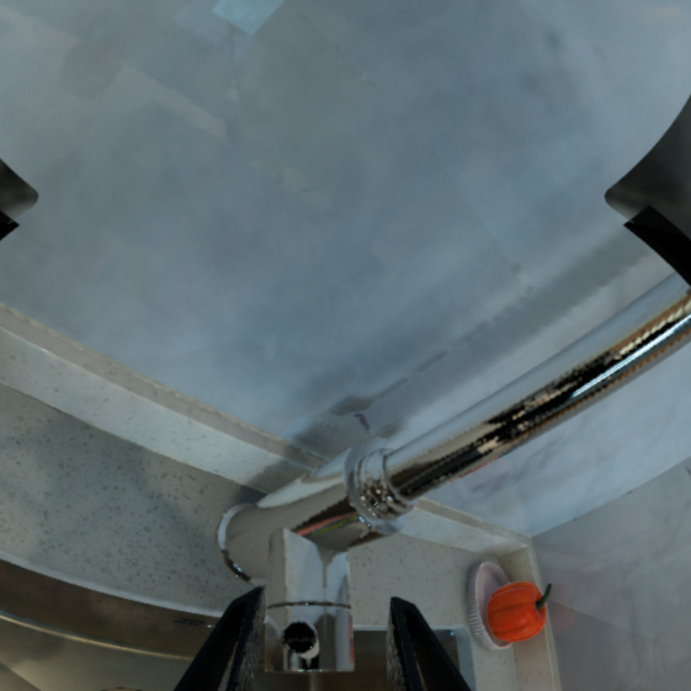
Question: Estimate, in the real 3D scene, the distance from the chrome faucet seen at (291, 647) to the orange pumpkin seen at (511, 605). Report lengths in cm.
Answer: 34.8cm

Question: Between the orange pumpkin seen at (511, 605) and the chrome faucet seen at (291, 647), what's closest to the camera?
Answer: the chrome faucet

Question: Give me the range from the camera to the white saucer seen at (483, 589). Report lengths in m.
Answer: 0.362m

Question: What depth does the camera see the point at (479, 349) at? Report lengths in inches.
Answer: 7.4in

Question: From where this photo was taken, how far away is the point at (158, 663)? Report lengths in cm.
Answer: 27.5cm

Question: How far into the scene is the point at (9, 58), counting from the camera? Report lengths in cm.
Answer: 7.6cm

